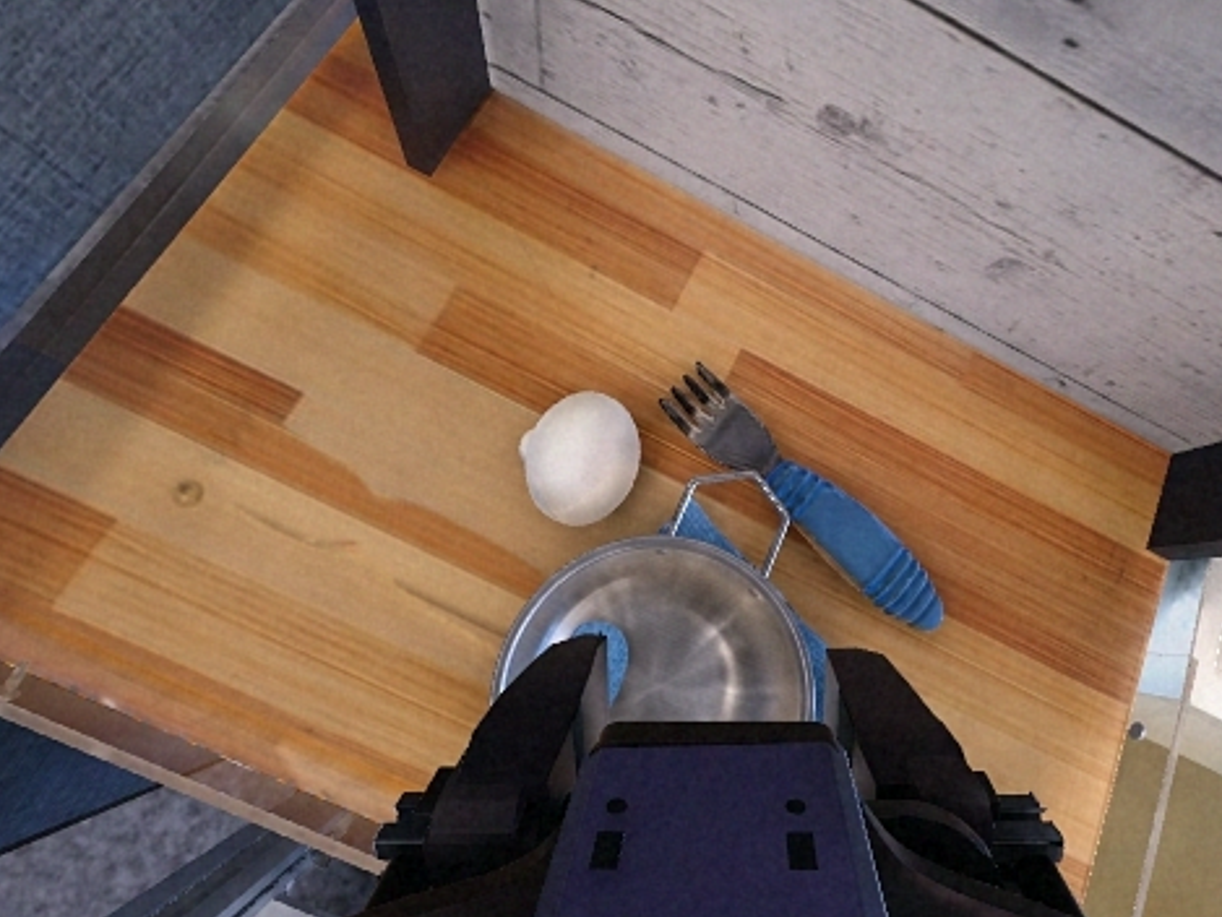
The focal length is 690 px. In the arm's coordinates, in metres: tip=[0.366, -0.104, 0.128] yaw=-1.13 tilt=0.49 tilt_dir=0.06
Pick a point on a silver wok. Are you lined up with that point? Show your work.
Silver wok: pixel (652, 587)
Going straight down, the gripper lands at: (663, 659)
Gap right in the picture ≈ -0.004 m
Gap up in the picture ≈ 0.024 m
Picture right, in the arm's axes = (cos(yaw), sin(yaw)) = (cos(-1.13), sin(-1.13)) = (0.427, -0.904)
Picture up, in the arm's axes = (-sin(yaw), cos(yaw)) = (0.904, 0.427)
Move = gap right × picture right + gap up × picture up = -0.004 × (0.427, -0.904) + 0.024 × (0.904, 0.427) = (0.020, 0.014) m
Goal = tip + move = (0.366, -0.104) + (0.020, 0.014) = (0.386, -0.090) m
Distance to move = √(0.020² + 0.014²) = 0.024 m
Lined up (within 0.02 m)? 0.024 ≥ 0.02, so no
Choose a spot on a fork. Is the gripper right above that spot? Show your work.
Fork: pixel (822, 501)
Going straight down, the gripper lands at: (663, 659)
Gap right in the picture ≈ 0.057 m
Gap up in the picture ≈ 0.055 m
Picture right, in the arm's axes = (cos(yaw), sin(yaw)) = (cos(-1.13), sin(-1.13)) = (0.427, -0.904)
Picture up, in the arm's axes = (-sin(yaw), cos(yaw)) = (0.904, 0.427)
Move = gap right × picture right + gap up × picture up = 0.057 × (0.427, -0.904) + 0.055 × (0.904, 0.427) = (0.074, -0.028) m
Goal = tip + move = (0.366, -0.104) + (0.074, -0.028) = (0.440, -0.132) m
Distance to move = √(0.074² + (-0.028)²) = 0.079 m
Lined up (within 0.02 m)? 0.079 ≥ 0.02, so no
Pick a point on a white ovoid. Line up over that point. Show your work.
White ovoid: pixel (569, 475)
Going straight down, the gripper lands at: (663, 659)
Gap right in the picture ≈ -0.034 m
Gap up in the picture ≈ 0.058 m
Picture right, in the arm's axes = (cos(yaw), sin(yaw)) = (cos(-1.13), sin(-1.13)) = (0.427, -0.904)
Picture up, in the arm's axes = (-sin(yaw), cos(yaw)) = (0.904, 0.427)
Move = gap right × picture right + gap up × picture up = -0.034 × (0.427, -0.904) + 0.058 × (0.904, 0.427) = (0.038, 0.056) m
Goal = tip + move = (0.366, -0.104) + (0.038, 0.056) = (0.404, -0.048) m
Distance to move = √(0.038² + 0.056²) = 0.068 m
Lined up before the move (within 0.02 m)? 0.068 ≥ 0.02, so no
